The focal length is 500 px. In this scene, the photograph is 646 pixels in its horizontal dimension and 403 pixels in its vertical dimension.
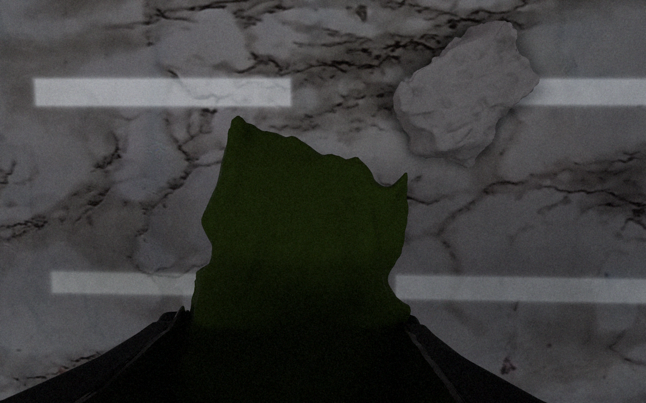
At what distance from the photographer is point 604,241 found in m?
0.236

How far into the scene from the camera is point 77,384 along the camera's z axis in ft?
0.292

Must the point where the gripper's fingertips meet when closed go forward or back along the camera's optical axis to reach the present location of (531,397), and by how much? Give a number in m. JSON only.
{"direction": "back", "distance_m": 0.056}

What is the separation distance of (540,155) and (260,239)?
0.159 m

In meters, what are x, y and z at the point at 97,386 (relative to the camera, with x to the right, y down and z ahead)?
(-0.041, 0.033, 0.090)

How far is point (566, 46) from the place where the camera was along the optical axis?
8.90 inches

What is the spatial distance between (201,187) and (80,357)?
0.109 metres

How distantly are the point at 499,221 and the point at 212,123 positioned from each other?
144 mm

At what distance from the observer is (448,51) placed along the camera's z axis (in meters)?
0.209

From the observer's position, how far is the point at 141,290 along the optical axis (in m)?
0.248

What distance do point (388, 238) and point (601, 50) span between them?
161 mm

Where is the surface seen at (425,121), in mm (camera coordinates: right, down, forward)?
(44, -35, 214)

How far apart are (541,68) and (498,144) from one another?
0.039 metres

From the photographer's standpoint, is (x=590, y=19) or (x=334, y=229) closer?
(x=334, y=229)

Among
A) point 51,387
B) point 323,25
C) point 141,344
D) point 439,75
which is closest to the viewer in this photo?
point 51,387

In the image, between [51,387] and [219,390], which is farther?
[219,390]

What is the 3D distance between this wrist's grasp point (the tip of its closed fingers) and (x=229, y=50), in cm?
14.0

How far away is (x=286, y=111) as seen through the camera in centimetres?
23.5

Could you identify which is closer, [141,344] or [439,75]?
[141,344]

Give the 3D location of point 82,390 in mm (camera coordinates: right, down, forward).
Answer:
(-42, 33, 87)

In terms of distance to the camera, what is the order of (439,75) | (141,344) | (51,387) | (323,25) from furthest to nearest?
(323,25) > (439,75) > (141,344) > (51,387)

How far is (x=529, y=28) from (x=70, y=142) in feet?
0.727

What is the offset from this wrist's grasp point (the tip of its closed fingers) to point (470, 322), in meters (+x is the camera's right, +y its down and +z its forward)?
(0.080, 0.031, 0.104)

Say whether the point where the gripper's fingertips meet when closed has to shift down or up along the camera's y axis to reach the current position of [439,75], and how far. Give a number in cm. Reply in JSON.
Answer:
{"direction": "up", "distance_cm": 8.2}

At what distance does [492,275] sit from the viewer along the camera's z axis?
0.788ft

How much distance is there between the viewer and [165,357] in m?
0.124

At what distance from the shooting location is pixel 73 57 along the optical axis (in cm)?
23.6
